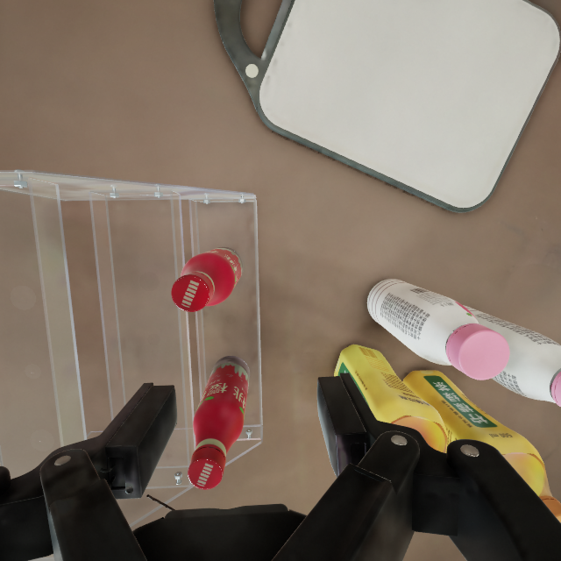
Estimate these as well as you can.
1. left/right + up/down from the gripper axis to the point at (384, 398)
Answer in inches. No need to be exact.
right by 4 in and down by 3 in
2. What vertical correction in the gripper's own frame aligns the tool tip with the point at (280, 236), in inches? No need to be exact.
up by 3 in
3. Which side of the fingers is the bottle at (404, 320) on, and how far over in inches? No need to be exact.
right by 5 in
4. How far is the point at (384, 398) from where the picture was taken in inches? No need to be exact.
12 in
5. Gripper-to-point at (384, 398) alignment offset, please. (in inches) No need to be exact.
right by 4 in and down by 3 in
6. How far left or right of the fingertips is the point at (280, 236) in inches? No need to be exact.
right by 1 in
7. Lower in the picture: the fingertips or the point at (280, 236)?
the fingertips
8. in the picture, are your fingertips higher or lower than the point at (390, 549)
higher
